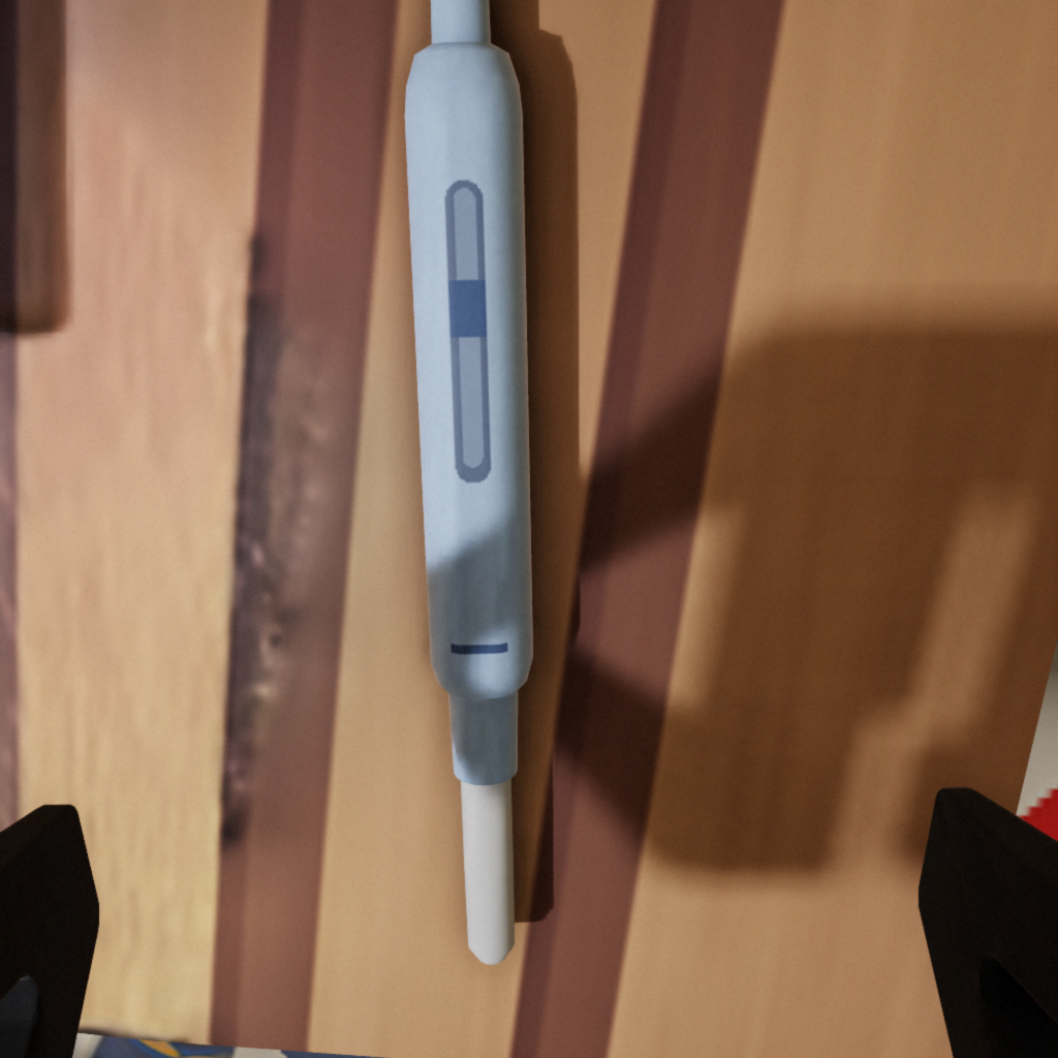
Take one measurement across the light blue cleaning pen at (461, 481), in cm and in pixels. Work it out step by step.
Actual size ≈ 1.2 cm
Endpoints: (422, 483), (529, 480)
Apparent size = √((529 − 422)² + (483 − 480)²) = 107 px
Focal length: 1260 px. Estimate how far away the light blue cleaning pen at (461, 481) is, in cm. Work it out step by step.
Depth = focal length × actual size / apparent size = 1260 × 1.2 / 107 = 14.1 cm
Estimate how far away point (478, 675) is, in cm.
14.4
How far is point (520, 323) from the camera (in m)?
0.134
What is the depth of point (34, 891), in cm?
10.1
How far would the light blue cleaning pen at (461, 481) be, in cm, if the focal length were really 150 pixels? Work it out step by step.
Depth = focal length × actual size / apparent size = 150 × 1.2 / 107 = 1.7 cm
